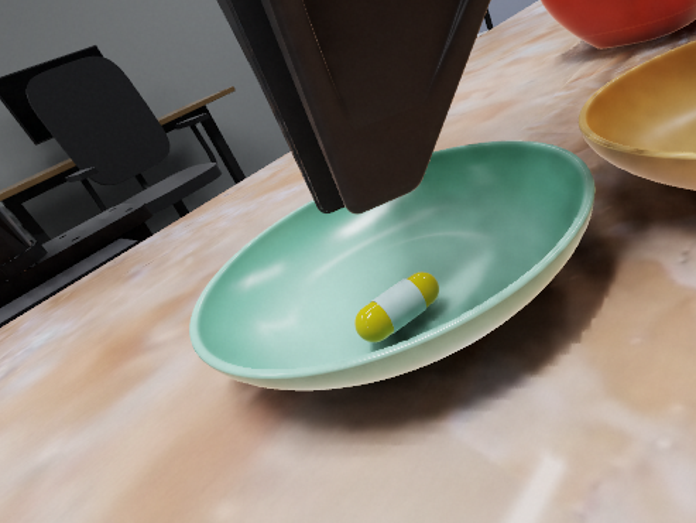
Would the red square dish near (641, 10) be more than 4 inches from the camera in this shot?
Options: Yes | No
Yes
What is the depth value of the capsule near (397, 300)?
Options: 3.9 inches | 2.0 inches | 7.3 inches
3.9 inches
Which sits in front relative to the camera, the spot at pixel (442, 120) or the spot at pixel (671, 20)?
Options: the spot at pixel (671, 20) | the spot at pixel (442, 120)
the spot at pixel (442, 120)
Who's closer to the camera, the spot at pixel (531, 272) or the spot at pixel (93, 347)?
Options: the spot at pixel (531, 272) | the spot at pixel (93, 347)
the spot at pixel (531, 272)
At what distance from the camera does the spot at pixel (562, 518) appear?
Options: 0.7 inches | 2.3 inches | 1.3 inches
2.3 inches
